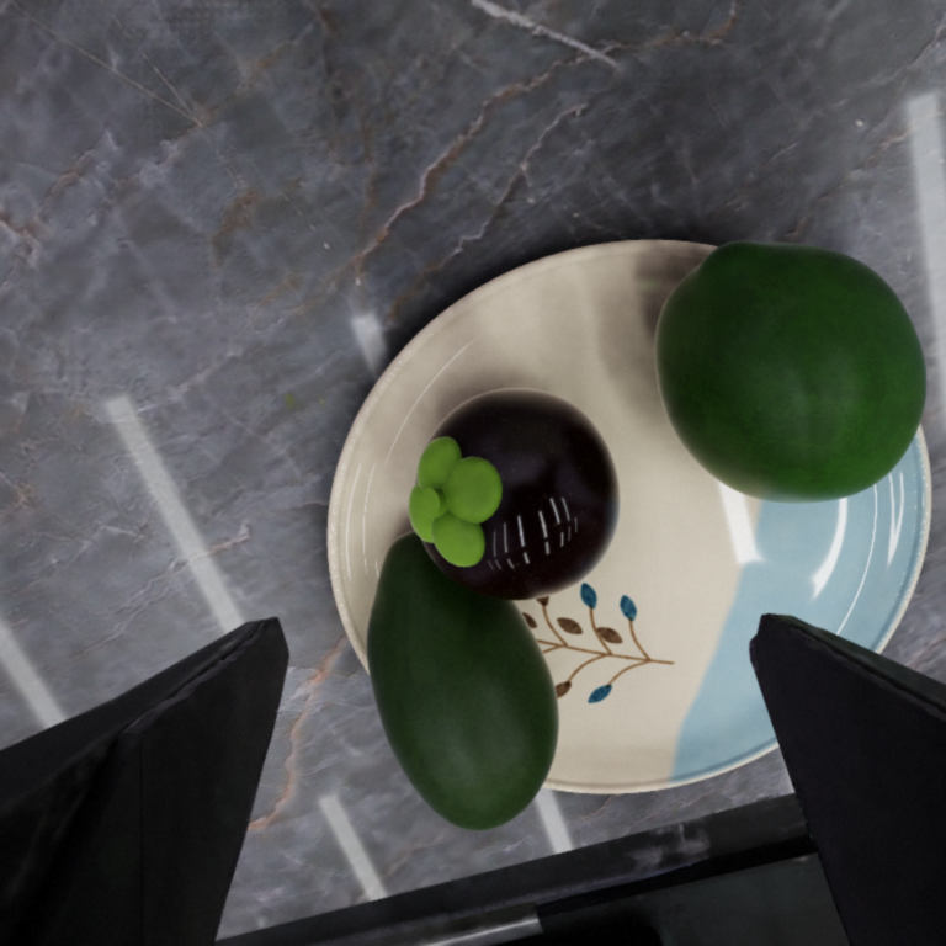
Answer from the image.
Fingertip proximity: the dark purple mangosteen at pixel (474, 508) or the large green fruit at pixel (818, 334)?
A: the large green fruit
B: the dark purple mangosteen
B
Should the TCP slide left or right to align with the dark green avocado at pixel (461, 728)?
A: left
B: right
A
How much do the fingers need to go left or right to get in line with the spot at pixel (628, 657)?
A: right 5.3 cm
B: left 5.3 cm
A
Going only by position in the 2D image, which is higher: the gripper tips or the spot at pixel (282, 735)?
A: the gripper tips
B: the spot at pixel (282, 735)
A
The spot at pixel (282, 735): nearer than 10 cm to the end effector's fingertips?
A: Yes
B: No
B
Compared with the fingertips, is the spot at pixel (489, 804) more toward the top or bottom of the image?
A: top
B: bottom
B
